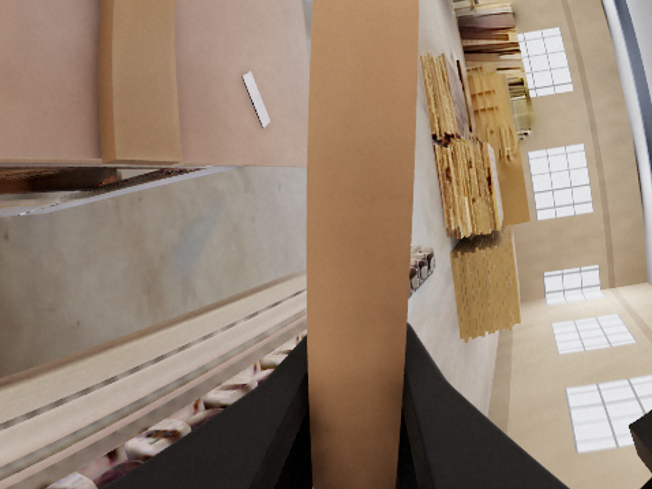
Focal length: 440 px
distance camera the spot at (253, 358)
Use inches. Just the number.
9.0
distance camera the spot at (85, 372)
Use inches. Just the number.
7.6
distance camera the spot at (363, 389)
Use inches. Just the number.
3.2
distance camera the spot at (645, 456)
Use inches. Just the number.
5.2
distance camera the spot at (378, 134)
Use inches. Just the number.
2.8
